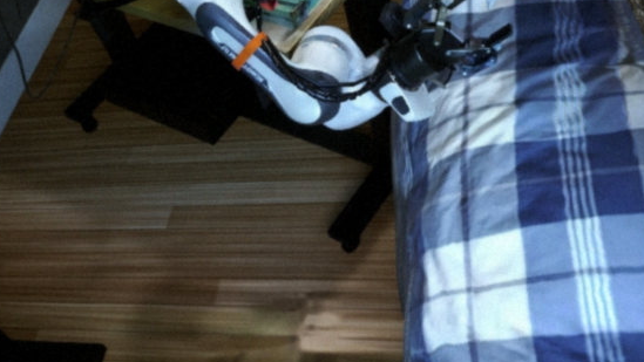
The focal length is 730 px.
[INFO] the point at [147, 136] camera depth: 2.36 metres
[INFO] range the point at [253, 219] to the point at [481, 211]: 1.08 metres
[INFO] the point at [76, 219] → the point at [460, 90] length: 1.41 metres
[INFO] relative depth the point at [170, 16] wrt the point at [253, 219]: -0.62 metres
